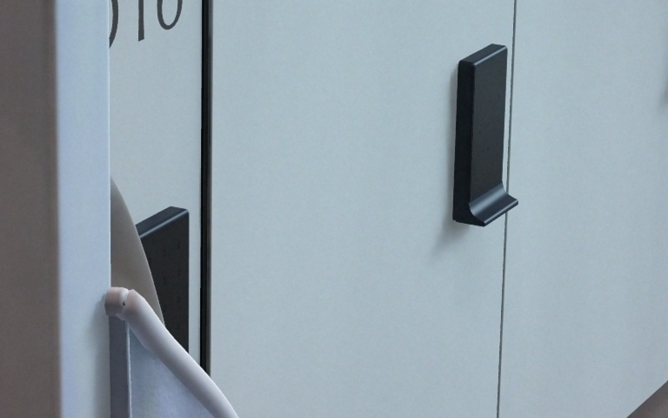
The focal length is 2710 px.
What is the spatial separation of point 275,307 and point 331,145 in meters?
0.10

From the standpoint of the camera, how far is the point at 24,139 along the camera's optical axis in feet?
1.62

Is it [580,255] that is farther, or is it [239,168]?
[580,255]

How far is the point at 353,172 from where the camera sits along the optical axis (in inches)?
60.19

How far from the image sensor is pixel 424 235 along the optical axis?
1630mm

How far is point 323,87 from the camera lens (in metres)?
1.48

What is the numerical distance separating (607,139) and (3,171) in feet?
4.62

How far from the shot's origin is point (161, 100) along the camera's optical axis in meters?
1.33

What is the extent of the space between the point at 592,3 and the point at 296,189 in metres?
0.42

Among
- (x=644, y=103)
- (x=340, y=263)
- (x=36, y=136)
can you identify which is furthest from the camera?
(x=644, y=103)

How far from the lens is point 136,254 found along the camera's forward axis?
1.979 ft

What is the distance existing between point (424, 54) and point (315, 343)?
0.19 metres

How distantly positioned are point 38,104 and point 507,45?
4.008 feet

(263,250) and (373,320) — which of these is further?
(373,320)

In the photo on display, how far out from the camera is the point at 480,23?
165.4 centimetres

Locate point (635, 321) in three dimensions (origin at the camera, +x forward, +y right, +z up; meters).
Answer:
(1.998, 0.222, -0.083)

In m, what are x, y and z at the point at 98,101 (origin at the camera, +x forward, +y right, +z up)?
(0.501, -0.043, 0.020)

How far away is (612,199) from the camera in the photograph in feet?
6.28

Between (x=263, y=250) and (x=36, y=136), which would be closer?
(x=36, y=136)

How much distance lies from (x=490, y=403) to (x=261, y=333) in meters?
0.35

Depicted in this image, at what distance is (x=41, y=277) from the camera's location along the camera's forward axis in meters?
0.50

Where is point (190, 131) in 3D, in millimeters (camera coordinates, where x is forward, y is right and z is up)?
(1360, -72, 39)

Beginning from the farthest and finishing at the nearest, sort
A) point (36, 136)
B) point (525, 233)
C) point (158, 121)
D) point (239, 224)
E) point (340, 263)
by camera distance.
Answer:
1. point (525, 233)
2. point (340, 263)
3. point (239, 224)
4. point (158, 121)
5. point (36, 136)
